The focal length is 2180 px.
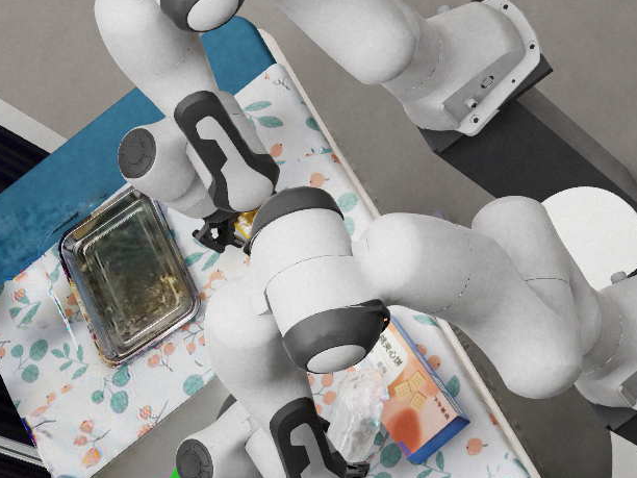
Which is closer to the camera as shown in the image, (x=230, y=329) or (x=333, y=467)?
(x=230, y=329)

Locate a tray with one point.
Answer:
[107, 249]

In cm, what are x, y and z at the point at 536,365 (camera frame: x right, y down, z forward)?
(25.8, 14.9, 257.6)

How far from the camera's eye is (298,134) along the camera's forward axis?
129.09 inches

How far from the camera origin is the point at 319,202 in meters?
2.454

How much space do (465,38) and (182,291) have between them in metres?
0.593

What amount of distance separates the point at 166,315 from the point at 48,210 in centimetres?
29.7

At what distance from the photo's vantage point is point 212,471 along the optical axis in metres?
2.754

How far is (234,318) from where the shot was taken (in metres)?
2.465

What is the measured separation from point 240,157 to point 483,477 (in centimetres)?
55.7

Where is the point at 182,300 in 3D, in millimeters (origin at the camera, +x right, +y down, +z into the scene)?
(-204, 92, 3292)

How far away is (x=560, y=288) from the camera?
2.618 meters

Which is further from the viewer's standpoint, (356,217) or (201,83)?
(356,217)

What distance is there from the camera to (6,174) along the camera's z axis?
3.805m

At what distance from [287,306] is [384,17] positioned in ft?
1.816

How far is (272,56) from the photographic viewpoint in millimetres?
3364

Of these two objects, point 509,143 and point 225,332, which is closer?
point 225,332

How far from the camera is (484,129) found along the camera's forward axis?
318.6cm
